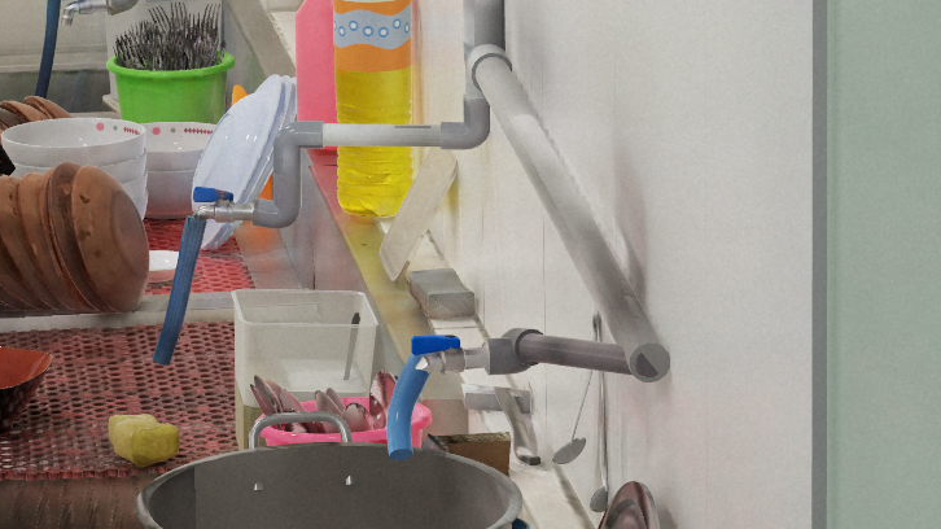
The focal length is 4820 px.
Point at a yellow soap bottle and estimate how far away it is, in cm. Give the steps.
Pixel: (383, 73)
Endpoints: (333, 19), (412, 19)
Apparent size = 412 - 333 = 79 px
Actual size ≈ 8.4 cm
Distance = focal length * actual size / apparent size = 4820 * 8.4 / 79 = 512.5 cm
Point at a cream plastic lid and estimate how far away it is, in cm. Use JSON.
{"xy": [406, 240], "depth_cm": 492.7}
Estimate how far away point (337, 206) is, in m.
5.27
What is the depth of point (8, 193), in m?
5.43
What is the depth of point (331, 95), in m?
5.51
